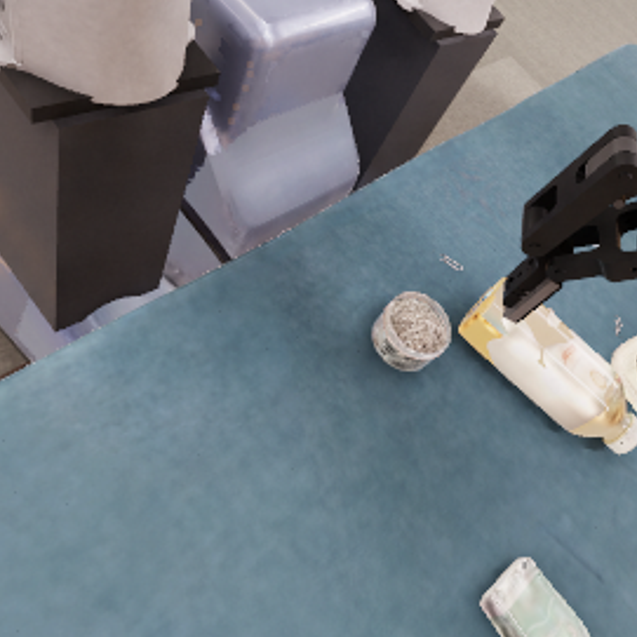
**Question:** I'm wondering whether the clear paper clip tub at <391, 349> is less wide than 5 centimetres.
**Answer:** No.

**Question:** Tell me the distance from the camera to the drink bottle at <579, 410>. Report lengths in cm.
**Answer:** 51.8 centimetres.

**Question:** Estimate the distance from the camera to the green tissue packet at <522, 605>. Report lengths in cm.
**Answer:** 42.7 centimetres.

**Question:** For this image, determine the depth of the clear paper clip tub at <391, 349>. Report lengths in cm.
**Answer:** 48.9 centimetres.

